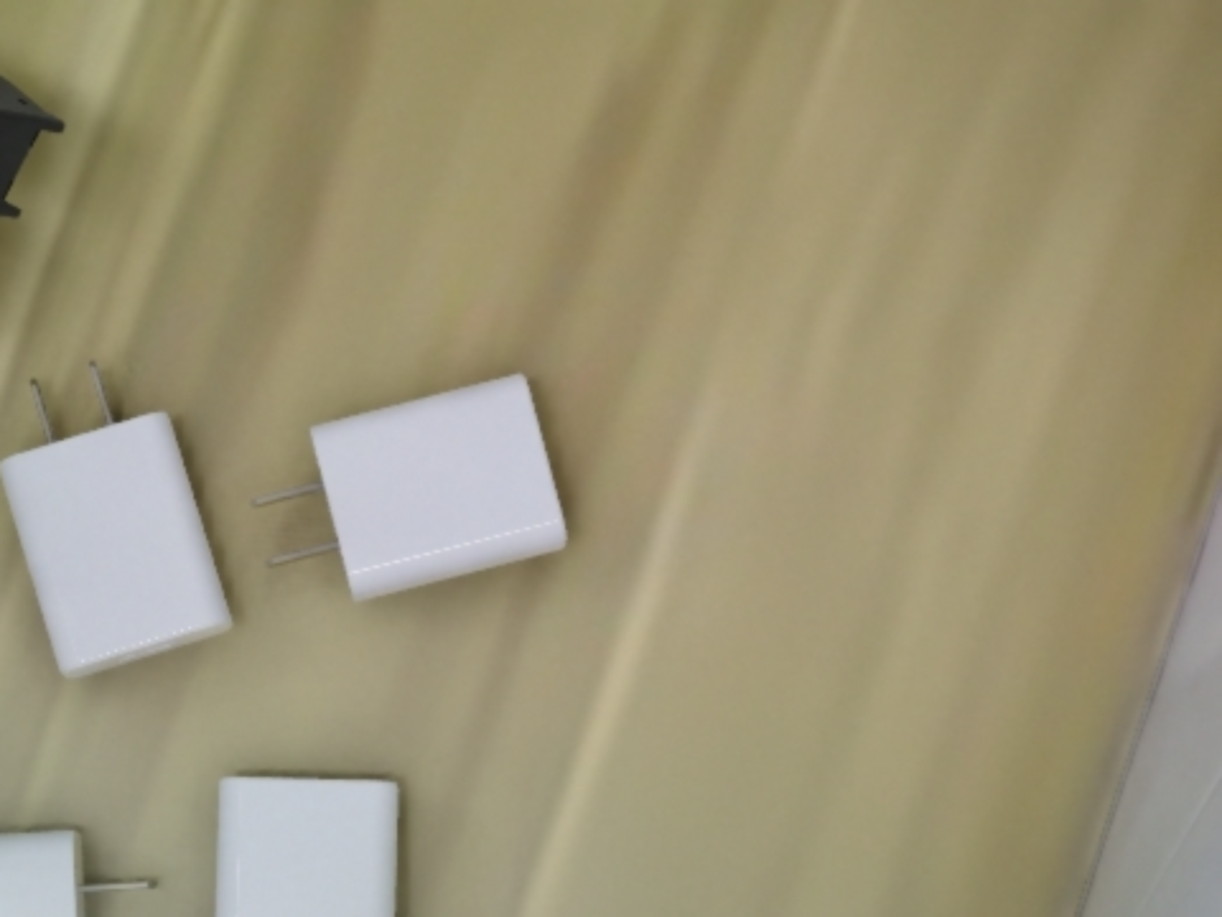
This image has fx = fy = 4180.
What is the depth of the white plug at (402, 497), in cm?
84.1
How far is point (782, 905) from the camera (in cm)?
86.6
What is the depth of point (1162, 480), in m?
0.877
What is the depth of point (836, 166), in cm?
88.5
